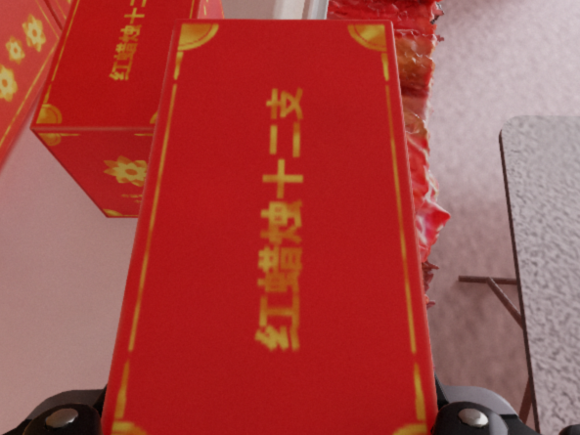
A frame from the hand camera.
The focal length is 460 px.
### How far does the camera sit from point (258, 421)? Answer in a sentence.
From where the picture was taken, point (258, 421) is about 83 millimeters away.

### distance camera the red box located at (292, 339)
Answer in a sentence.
The range from the camera to the red box located at (292, 339) is 90 millimeters.

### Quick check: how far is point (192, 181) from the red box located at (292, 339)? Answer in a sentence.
Measured in 3D, the distance from point (192, 181) to the red box located at (292, 339) is 44 millimeters.

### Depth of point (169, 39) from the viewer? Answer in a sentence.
From the lens, point (169, 39) is about 212 millimeters away.

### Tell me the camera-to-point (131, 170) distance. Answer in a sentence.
Measured from the camera, point (131, 170) is 216 millimeters away.

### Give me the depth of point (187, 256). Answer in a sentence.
The distance from the camera to point (187, 256) is 98 millimeters.

